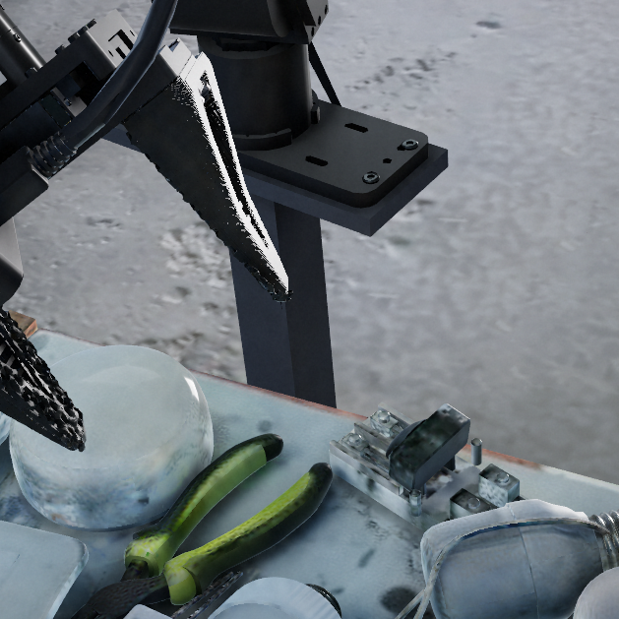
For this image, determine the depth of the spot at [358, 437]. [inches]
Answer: 25.5
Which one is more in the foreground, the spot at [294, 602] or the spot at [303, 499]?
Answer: spot at [294, 602]
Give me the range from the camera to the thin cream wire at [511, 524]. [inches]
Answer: 22.1
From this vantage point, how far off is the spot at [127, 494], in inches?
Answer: 24.9
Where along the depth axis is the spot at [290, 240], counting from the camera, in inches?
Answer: 35.6
